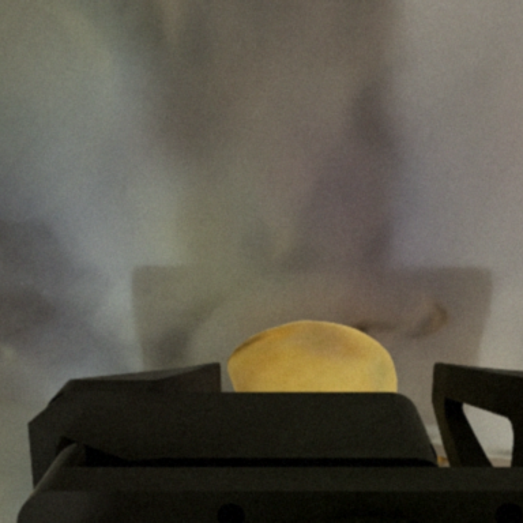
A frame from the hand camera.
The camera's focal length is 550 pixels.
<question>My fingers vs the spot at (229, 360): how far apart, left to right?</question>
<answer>Left: 3.3 cm.</answer>
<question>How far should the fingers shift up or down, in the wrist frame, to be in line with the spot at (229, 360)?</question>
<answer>Up: 0.5 cm.</answer>
